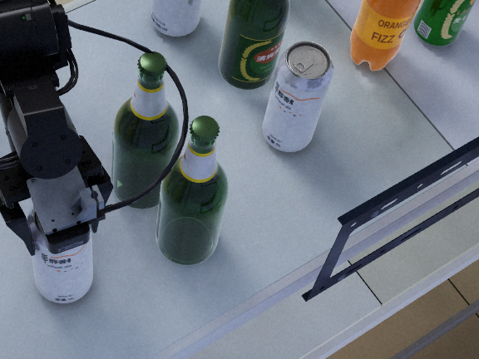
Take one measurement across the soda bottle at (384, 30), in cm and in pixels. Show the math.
Actual size ≈ 6.6 cm
Opposite edges: (356, 19), (403, 38)
Apparent size = √((403 - 356)² + (38 - 19)²) = 51 px
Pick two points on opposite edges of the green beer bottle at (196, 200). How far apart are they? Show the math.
Actual size ≈ 7.4 cm
Opposite edges: (159, 196), (226, 204)
Apparent size = √((226 - 159)² + (204 - 196)²) = 67 px
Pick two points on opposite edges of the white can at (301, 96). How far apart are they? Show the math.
Actual size ≈ 6.5 cm
Opposite edges: (272, 87), (323, 104)
Apparent size = √((323 - 272)² + (104 - 87)²) = 54 px
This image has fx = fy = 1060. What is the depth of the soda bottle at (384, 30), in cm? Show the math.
Distance from the camera = focal length × actual size / apparent size = 1060 × 6.6 / 51 = 137.2 cm
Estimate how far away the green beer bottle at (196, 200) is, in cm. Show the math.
Distance from the camera = focal length × actual size / apparent size = 1060 × 7.4 / 67 = 117.1 cm
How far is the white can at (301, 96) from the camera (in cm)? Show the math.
Distance from the camera = focal length × actual size / apparent size = 1060 × 6.5 / 54 = 127.6 cm
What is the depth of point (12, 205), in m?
1.04
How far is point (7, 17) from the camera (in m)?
0.95
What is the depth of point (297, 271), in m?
1.29
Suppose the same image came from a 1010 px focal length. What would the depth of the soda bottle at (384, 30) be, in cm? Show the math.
Distance from the camera = focal length × actual size / apparent size = 1010 × 6.6 / 51 = 130.7 cm
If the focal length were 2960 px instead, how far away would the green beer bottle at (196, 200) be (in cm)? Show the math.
Distance from the camera = focal length × actual size / apparent size = 2960 × 7.4 / 67 = 326.9 cm
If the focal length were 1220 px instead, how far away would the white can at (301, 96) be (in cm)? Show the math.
Distance from the camera = focal length × actual size / apparent size = 1220 × 6.5 / 54 = 146.9 cm
